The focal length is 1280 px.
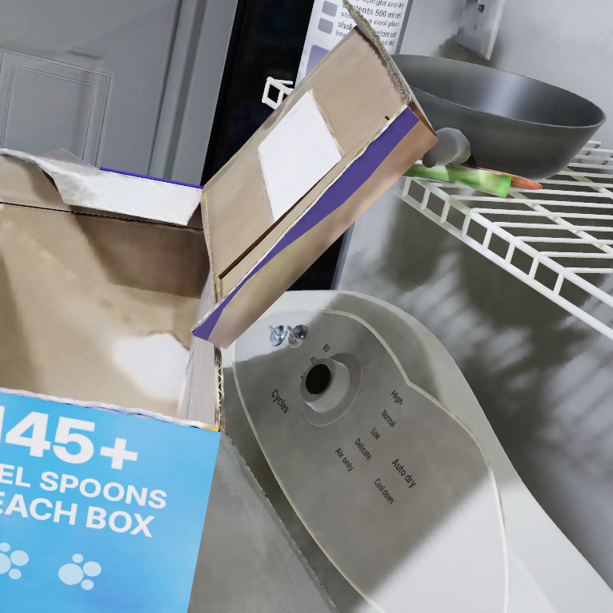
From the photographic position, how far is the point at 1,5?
227.3cm

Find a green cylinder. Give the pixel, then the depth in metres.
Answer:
(485, 183), 0.965 metres

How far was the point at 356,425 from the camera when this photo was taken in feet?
3.390

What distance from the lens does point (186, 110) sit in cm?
234.4

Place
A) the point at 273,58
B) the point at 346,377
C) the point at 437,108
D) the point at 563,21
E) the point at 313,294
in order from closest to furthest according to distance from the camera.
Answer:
the point at 437,108 → the point at 346,377 → the point at 313,294 → the point at 563,21 → the point at 273,58

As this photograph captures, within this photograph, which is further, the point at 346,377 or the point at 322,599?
the point at 346,377

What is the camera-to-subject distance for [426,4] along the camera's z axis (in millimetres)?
1533

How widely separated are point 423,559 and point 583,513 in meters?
0.409

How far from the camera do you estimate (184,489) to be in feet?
2.170

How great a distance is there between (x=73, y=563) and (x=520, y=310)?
0.786 metres

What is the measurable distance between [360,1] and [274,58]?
142.2 centimetres

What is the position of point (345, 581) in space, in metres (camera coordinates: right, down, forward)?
(0.029, 0.205, 0.959)

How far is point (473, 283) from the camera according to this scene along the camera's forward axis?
1.438 metres

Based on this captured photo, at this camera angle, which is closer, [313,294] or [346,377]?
[346,377]

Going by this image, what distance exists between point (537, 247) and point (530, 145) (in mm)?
364

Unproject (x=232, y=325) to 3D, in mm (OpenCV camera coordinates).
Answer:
(-36, 9, 628)

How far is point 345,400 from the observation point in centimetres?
105.3

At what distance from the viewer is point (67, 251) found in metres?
0.895
